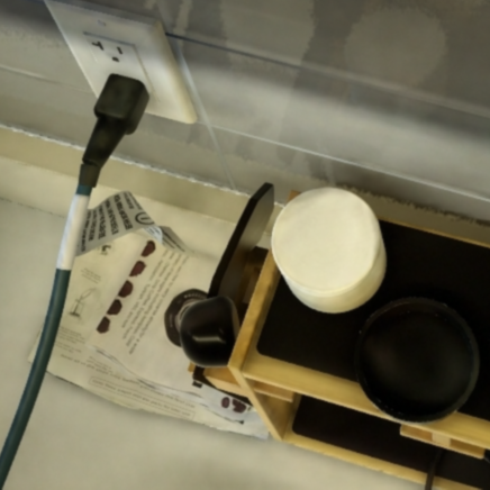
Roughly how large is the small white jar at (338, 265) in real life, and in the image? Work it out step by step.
Physical size ~ 7.4 cm
Edge pixels: (302, 193), (359, 306)
Size in pixels = sqrt((359 - 302)**2 + (306 - 193)**2) = 127 px
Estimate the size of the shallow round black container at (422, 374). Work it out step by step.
Physical size ~ 7.1 cm
Edge pixels: (372, 315), (461, 405)
Size in pixels = sqrt((461 - 372)**2 + (405 - 315)**2) = 127 px
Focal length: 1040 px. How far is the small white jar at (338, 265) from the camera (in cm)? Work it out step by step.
Distance = focal length * physical size / size in pixels = 1040 * 7.4 / 127 = 60.6 cm
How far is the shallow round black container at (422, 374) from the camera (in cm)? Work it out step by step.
Distance = focal length * physical size / size in pixels = 1040 * 7.1 / 127 = 58.1 cm
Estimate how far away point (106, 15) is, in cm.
56.4
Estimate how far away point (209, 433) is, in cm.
77.7
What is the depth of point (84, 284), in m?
0.829
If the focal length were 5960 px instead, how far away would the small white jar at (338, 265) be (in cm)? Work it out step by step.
Distance = focal length * physical size / size in pixels = 5960 * 7.4 / 127 = 347.3 cm
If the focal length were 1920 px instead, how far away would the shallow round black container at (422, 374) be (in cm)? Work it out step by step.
Distance = focal length * physical size / size in pixels = 1920 * 7.1 / 127 = 107.3 cm
